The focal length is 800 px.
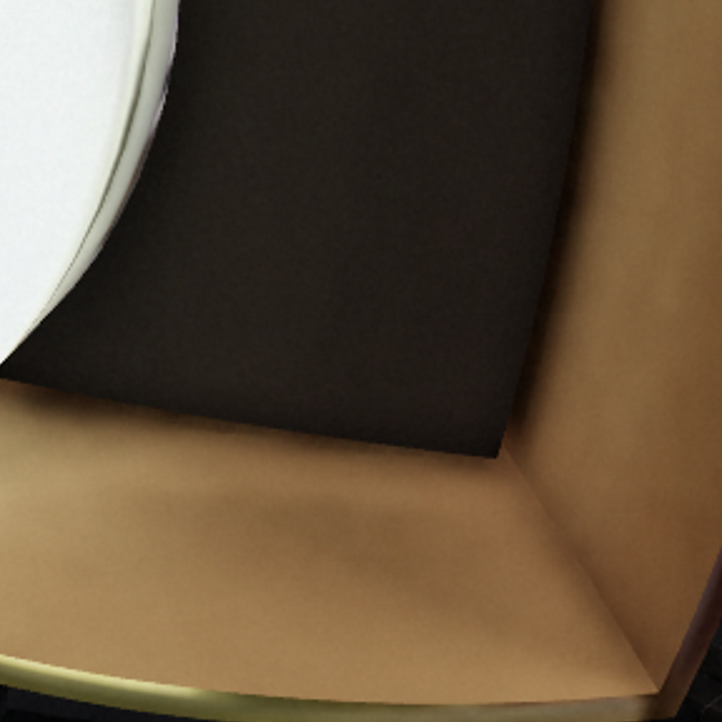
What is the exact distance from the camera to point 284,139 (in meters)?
0.078

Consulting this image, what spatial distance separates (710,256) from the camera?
5.8 centimetres

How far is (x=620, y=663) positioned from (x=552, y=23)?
6.0 cm

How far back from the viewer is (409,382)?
88 millimetres

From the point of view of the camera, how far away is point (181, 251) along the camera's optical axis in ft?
0.268

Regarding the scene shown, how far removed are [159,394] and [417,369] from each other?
29 mm

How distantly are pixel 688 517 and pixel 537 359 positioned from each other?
36 millimetres

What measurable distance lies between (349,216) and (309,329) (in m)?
0.013

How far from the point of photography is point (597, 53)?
0.257 ft

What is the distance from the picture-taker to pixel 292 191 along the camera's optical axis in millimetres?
80

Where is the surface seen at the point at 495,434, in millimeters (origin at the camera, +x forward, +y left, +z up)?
(91, -15, -9)

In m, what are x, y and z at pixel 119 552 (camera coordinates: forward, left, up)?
(0.064, 0.020, -0.017)

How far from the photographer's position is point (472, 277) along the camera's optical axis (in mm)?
85

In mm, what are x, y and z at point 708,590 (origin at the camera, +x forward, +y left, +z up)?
(54, -26, -17)

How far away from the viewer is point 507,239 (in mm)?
83

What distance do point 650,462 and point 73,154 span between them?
0.051 meters

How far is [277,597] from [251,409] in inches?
1.16

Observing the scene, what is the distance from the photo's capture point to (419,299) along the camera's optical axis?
0.085 metres
